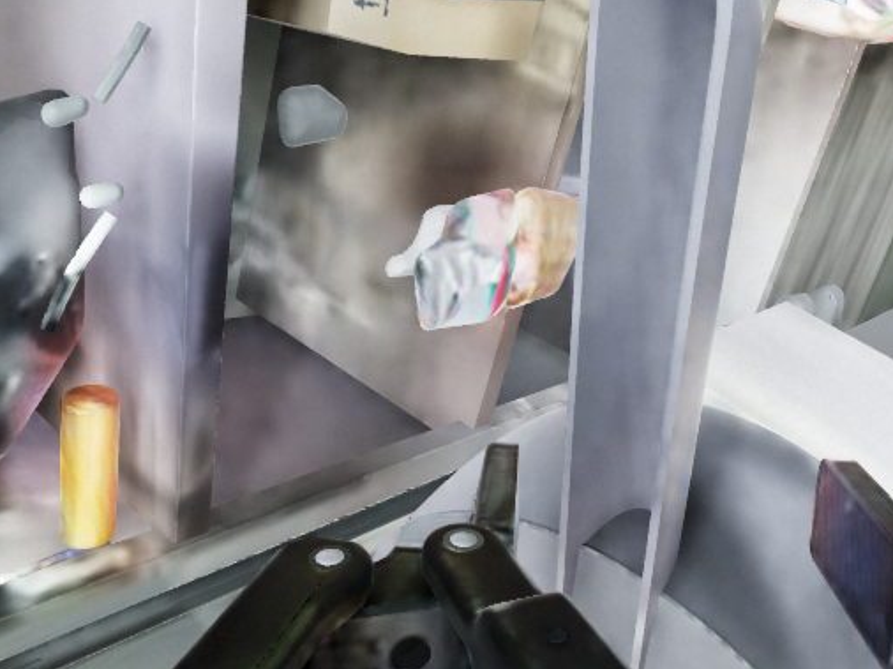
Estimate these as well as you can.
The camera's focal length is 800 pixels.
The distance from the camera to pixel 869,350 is 0.370 m.
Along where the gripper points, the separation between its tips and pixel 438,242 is 0.387 m.
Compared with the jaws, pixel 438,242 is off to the left.
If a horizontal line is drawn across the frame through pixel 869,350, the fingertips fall below it.
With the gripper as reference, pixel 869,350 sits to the right.
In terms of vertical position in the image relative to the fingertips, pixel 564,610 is further down.
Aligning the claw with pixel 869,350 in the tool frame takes 0.127 m to the right and 0.031 m down.
